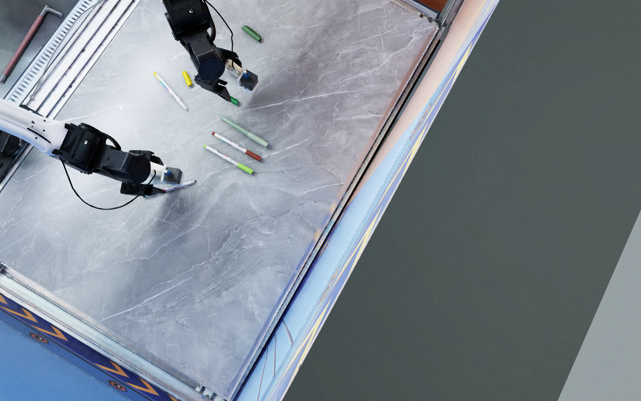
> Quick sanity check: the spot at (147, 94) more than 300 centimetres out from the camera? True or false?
false
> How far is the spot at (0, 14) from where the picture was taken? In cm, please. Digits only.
135
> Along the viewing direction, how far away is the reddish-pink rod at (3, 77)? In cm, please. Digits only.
131
